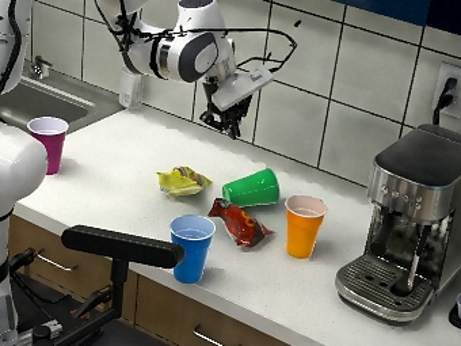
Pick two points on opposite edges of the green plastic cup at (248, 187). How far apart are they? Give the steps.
Physical span ≈ 13.3 cm
Endpoints: (222, 189), (279, 185)
Span in pixels = √((279 - 222)² + (189 - 185)²) = 57 px
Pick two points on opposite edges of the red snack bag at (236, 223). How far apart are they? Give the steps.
Physical span ≈ 12.8 cm
Endpoints: (213, 207), (260, 241)
Span in pixels = √((260 - 213)² + (241 - 207)²) = 58 px
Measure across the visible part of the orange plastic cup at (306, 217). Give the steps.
Physical span ≈ 13.5 cm
Endpoints: (306, 195), (306, 257)
Span in pixels = 257 - 195 = 62 px
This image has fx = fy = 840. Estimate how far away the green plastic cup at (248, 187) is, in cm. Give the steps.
Depth = focal length · physical span / span in pixels = 840 · 13.3 / 57 = 196.0 cm
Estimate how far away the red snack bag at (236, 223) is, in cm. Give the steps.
Depth = focal length · physical span / span in pixels = 840 · 12.8 / 58 = 185.4 cm
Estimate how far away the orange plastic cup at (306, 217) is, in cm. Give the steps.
Depth = focal length · physical span / span in pixels = 840 · 13.5 / 62 = 182.9 cm
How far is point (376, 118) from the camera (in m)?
2.086
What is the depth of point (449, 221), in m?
1.682
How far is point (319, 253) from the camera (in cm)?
185.6
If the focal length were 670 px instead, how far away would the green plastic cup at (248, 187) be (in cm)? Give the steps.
Depth = focal length · physical span / span in pixels = 670 · 13.3 / 57 = 156.3 cm
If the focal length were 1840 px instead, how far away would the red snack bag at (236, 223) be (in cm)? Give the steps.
Depth = focal length · physical span / span in pixels = 1840 · 12.8 / 58 = 406.1 cm
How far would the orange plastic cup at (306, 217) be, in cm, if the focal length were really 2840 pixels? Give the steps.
Depth = focal length · physical span / span in pixels = 2840 · 13.5 / 62 = 618.4 cm
